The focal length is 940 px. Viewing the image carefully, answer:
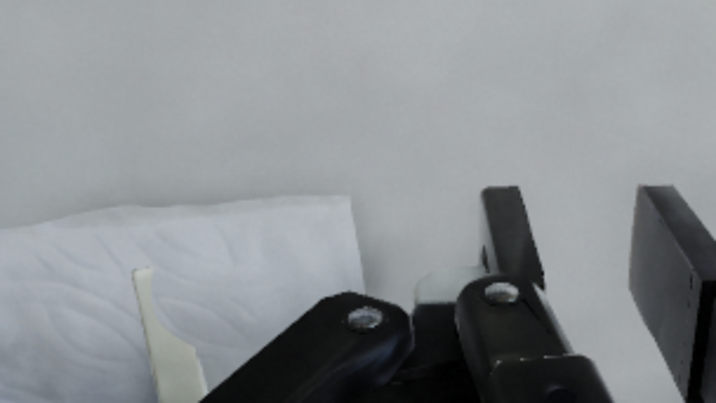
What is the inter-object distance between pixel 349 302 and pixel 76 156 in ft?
0.387

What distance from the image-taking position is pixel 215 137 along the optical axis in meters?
0.218

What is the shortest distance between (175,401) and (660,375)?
12.6 centimetres

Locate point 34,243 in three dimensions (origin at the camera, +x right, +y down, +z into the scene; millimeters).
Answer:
(-76, 10, 230)

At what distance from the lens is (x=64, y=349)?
239 millimetres

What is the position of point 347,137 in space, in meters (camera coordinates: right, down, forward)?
(-0.002, -0.015, 0.217)

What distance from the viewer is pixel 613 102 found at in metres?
0.210

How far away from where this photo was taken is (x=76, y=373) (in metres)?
0.244

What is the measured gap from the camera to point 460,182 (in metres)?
0.221

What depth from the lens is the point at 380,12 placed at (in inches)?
7.97

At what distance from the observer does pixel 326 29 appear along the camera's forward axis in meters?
0.205

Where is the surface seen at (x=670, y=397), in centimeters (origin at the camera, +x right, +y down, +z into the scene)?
(8.4, 5.2, 25.0)

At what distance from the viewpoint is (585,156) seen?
0.712 feet

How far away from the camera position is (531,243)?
145mm
